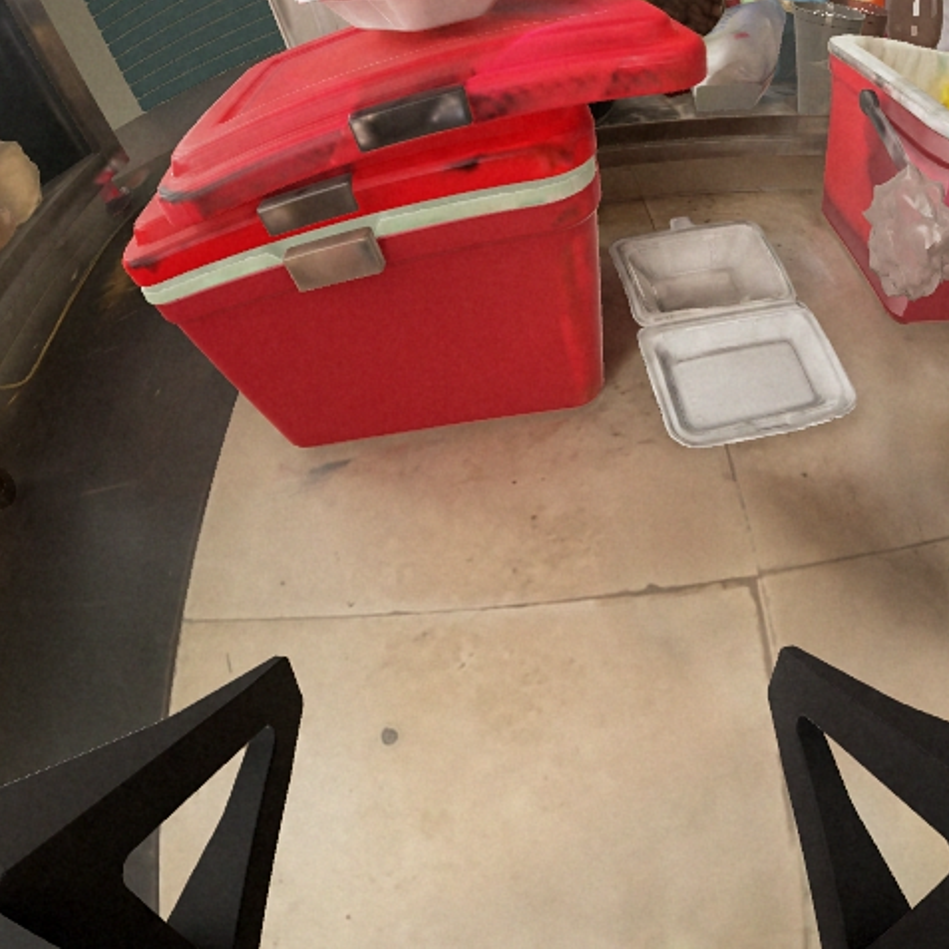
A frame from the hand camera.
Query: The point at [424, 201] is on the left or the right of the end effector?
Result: left
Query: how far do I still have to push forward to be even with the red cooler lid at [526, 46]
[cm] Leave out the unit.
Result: 22
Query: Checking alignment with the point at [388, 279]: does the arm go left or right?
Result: left
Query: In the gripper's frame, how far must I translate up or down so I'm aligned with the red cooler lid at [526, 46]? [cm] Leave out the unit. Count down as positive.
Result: -19
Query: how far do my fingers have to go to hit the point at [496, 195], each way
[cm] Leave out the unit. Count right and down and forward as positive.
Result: [-2, -10, 25]
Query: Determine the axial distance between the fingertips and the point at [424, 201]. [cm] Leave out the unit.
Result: 26
